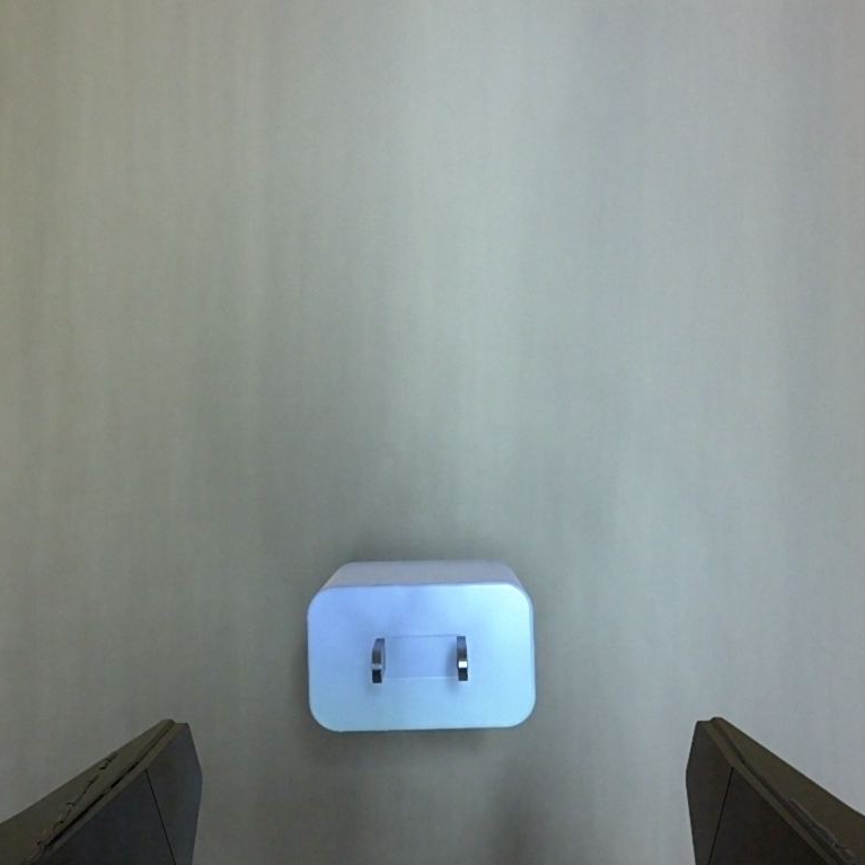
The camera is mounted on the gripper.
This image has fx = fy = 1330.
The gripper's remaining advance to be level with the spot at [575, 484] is 0.10 meters.
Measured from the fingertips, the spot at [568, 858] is 0.13 meters away.
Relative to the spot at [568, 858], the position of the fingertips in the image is higher.
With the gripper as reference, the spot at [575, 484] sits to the right.
